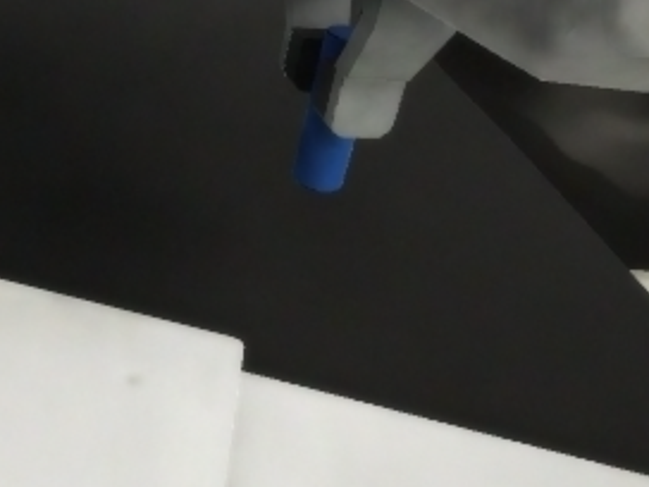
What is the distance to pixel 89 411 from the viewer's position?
0.162 meters

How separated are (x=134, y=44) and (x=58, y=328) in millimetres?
271

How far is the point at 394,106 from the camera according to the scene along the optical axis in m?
0.198

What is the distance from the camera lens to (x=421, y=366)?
23.8 centimetres

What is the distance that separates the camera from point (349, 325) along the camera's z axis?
24.4 cm

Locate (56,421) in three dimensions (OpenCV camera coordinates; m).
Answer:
(-0.062, 0.041, 0.157)

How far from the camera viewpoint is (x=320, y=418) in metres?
0.200

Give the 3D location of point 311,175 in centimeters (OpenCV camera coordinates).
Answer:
(-0.6, -2.1, 22.2)

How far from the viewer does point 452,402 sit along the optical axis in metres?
0.229

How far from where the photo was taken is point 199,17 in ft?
1.531

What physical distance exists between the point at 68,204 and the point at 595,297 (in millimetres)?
194

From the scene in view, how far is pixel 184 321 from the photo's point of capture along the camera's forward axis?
0.224 meters

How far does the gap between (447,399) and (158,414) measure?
3.70 inches

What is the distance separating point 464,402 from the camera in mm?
231

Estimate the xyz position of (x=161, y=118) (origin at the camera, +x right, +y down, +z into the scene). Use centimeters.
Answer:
(-8.1, -6.1, 33.1)
